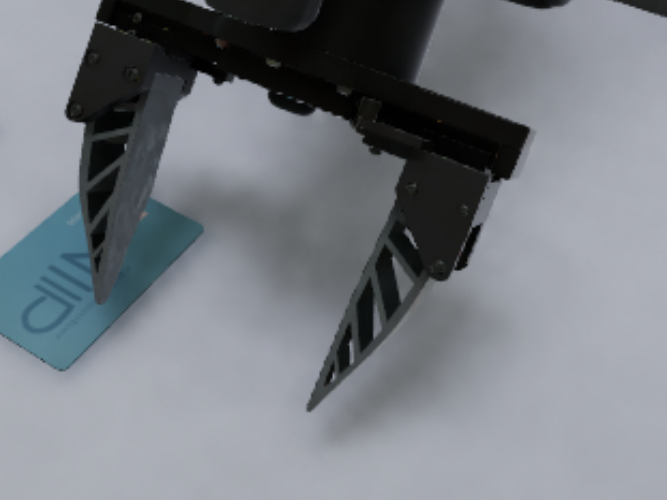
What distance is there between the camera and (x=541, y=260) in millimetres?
402

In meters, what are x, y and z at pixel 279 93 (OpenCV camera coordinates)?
(-0.016, -0.046, 0.287)

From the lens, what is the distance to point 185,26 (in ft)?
0.993

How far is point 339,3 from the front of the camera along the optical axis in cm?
26.7

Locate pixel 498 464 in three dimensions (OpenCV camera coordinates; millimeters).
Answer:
(53, 69, 335)

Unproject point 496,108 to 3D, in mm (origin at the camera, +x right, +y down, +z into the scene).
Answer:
(77, -68, 467)

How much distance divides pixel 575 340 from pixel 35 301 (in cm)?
19.9

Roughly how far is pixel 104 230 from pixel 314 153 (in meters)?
0.130

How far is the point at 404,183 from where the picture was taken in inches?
10.94

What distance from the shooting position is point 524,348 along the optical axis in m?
0.370

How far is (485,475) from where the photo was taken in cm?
33.2

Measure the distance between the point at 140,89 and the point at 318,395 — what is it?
0.360ft

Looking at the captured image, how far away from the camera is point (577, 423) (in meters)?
0.350

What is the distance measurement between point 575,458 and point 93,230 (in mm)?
177

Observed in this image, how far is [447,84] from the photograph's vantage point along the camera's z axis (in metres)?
0.476

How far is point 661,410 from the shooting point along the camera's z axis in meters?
0.359
